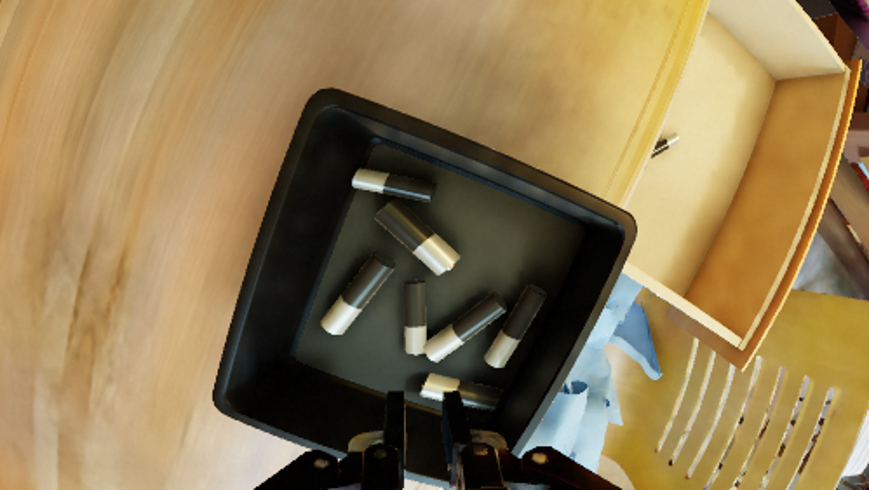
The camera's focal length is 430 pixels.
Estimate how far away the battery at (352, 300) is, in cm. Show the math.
Actual size ≈ 5.2 cm
Opposite edges: (328, 331), (387, 256)
Size in the image = √((387 − 328)² + (331 − 256)²) = 95 px
Distance from the camera = focal length × actual size / size in the image = 430 × 5.2 / 95 = 23.5 cm
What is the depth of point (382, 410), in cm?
23.9
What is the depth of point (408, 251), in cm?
23.4
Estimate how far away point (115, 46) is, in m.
0.215
